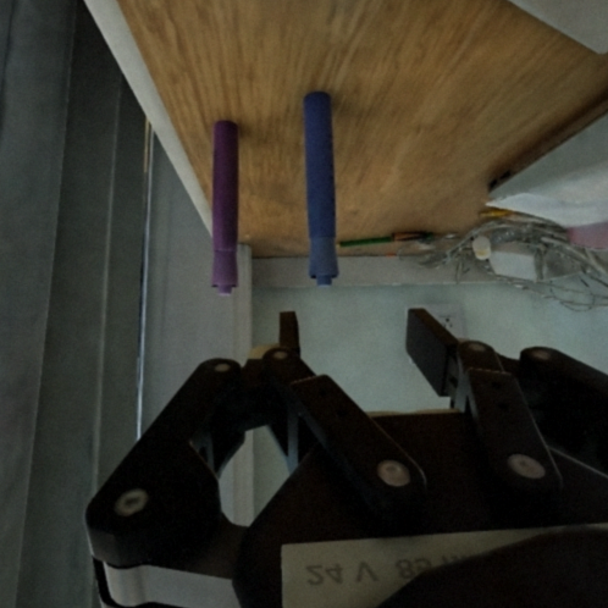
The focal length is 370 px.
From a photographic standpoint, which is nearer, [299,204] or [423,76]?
[423,76]

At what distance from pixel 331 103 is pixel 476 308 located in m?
0.61

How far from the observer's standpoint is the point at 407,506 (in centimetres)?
6.7

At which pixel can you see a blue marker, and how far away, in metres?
(316,111), 0.215 metres

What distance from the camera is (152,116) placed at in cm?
24.3

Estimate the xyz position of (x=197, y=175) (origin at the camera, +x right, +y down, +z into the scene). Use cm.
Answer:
(-9.9, -12.0, 32.7)

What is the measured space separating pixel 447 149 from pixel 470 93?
0.07 m

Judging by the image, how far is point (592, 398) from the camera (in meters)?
0.11

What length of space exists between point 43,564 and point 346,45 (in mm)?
514

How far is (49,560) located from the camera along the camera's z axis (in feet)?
1.25

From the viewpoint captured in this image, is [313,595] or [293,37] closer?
[313,595]

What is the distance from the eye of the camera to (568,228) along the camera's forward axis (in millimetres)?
433

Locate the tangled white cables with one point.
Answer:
(556, 239)

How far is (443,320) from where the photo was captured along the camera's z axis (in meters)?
0.71

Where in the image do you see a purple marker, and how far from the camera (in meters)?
(228, 183), 0.239 meters

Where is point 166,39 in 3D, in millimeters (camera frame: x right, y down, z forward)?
(-69, -134, 172)

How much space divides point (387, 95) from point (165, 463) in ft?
0.77

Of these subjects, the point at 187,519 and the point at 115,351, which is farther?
the point at 115,351

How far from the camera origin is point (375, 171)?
334mm

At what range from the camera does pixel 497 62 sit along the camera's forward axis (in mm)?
199
